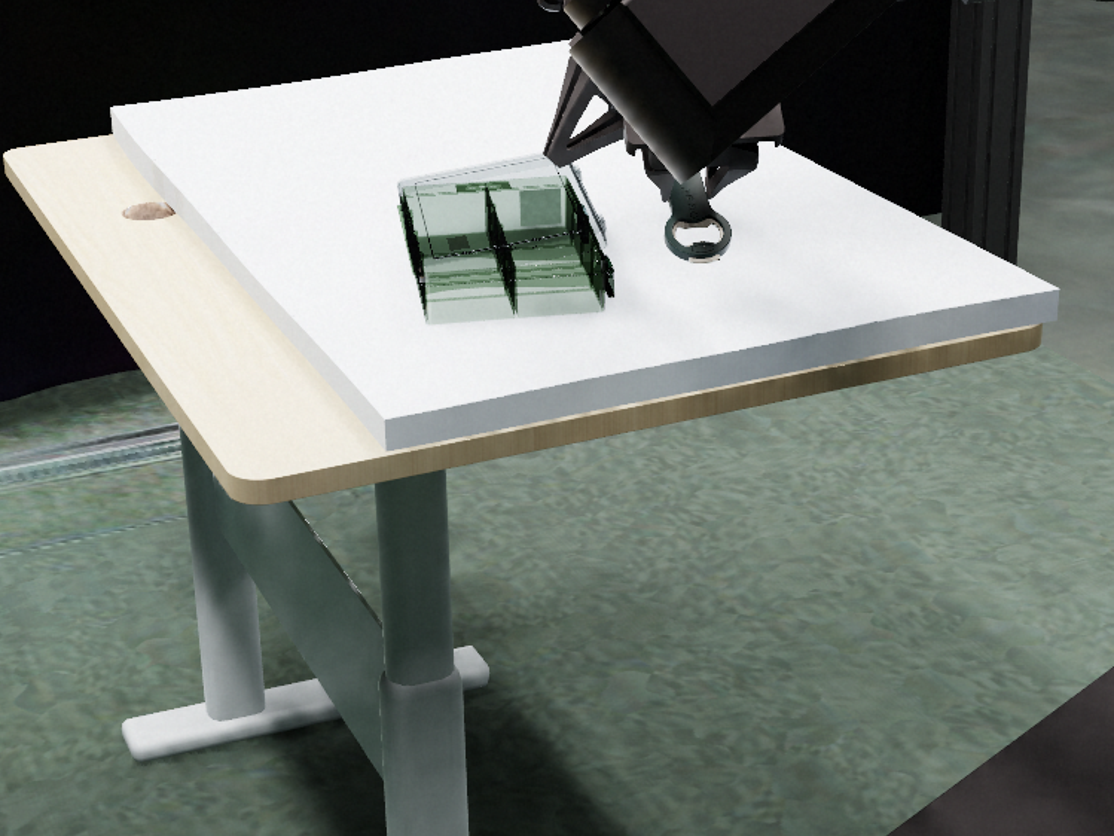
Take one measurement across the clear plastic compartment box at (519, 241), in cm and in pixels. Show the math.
Real size: about 13.8 cm
Edge pixels: (410, 262), (606, 225)
Size in pixels = sqrt((606 - 410)^2 + (262 - 225)^2) = 199 px
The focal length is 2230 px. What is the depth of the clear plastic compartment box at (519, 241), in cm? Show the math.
Depth = focal length * real size / size in pixels = 2230 * 13.8 / 199 = 154.6 cm
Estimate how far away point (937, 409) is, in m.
2.888
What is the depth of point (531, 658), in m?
2.366
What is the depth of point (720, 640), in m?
2.379
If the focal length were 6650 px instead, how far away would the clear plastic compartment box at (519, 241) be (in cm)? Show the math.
Depth = focal length * real size / size in pixels = 6650 * 13.8 / 199 = 461.2 cm
